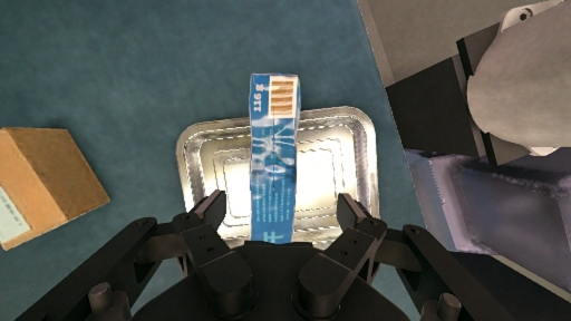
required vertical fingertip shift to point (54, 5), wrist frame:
up 20 centimetres
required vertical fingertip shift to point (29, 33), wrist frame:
up 16 centimetres
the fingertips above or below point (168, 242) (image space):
above
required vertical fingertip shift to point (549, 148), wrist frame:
up 2 centimetres
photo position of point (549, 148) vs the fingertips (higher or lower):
higher
